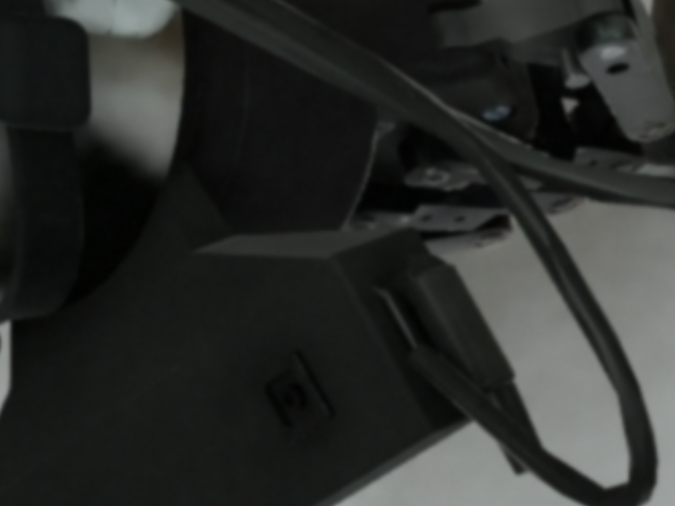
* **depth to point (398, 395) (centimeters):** 47.9
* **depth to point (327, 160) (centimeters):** 55.6
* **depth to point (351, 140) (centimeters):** 55.8
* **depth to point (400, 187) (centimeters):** 61.3
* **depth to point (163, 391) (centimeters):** 51.7
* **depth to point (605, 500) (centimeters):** 44.4
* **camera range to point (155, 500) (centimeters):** 52.8
